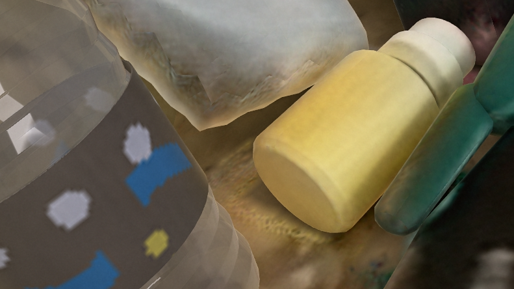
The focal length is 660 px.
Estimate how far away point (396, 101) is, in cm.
17.7
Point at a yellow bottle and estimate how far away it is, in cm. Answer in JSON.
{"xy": [399, 82], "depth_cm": 17.9}
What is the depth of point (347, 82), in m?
0.181
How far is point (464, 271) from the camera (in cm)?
12.9
